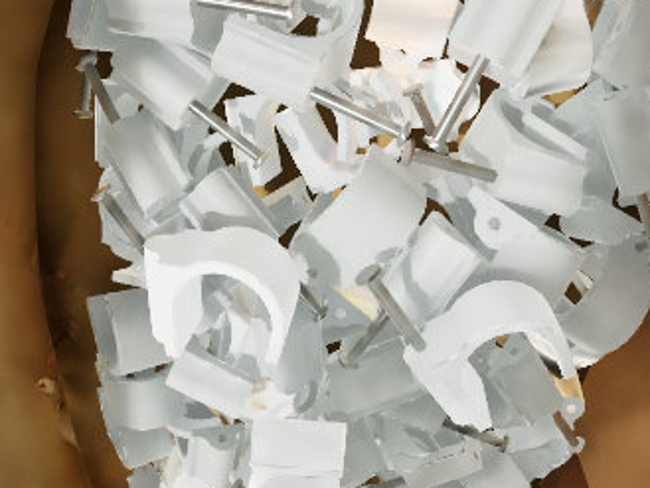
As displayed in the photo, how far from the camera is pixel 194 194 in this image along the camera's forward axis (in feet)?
0.284

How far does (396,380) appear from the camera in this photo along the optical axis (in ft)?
0.293

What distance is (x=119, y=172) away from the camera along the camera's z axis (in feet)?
0.288

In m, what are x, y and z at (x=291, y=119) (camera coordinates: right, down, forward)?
(-0.006, -0.021, 0.086)

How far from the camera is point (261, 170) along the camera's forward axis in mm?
90

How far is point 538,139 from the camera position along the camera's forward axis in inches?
3.29

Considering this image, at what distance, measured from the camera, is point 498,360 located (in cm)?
8.8

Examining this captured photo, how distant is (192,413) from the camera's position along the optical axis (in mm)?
121

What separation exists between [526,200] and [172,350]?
58mm

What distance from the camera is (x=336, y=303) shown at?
94 millimetres

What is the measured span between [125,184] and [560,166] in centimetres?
7.3

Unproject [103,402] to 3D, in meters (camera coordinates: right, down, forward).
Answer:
(-0.057, 0.039, 0.122)

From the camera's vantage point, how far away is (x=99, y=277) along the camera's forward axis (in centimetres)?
12.0

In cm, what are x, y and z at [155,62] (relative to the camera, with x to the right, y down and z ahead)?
(-2.8, -2.7, 7.7)
